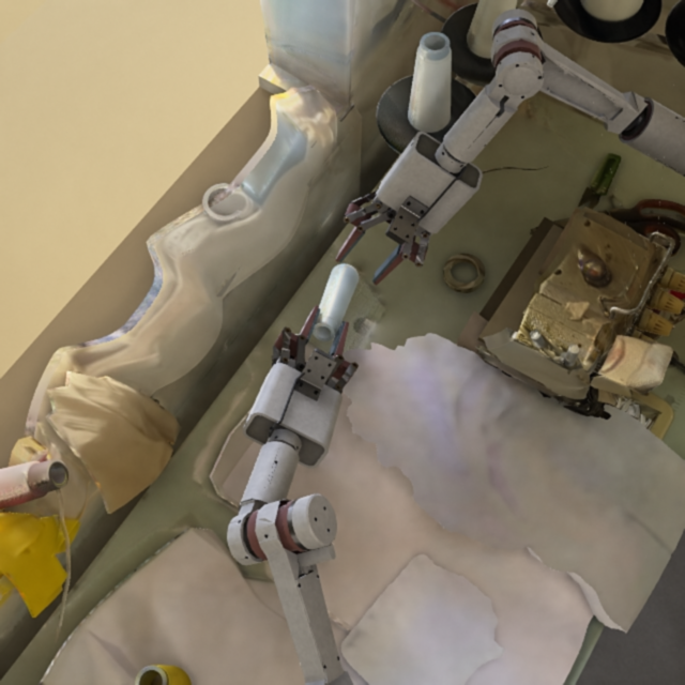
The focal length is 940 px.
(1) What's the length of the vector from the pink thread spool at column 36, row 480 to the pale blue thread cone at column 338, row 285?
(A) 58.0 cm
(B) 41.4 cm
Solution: B
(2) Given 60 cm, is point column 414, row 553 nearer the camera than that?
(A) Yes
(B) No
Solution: B
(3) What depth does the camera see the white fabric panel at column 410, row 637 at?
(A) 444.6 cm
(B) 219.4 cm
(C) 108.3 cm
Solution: C
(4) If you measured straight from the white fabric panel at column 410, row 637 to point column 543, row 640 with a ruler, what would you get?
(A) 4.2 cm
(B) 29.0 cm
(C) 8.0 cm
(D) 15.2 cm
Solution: D
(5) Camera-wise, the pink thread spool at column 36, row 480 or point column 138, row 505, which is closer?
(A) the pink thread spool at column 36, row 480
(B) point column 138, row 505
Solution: A
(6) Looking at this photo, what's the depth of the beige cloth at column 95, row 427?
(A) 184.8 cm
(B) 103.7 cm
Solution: B
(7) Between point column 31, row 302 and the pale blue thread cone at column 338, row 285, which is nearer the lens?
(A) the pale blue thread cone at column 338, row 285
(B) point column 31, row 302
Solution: A
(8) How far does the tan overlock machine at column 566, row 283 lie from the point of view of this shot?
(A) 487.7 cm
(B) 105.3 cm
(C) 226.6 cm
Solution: B
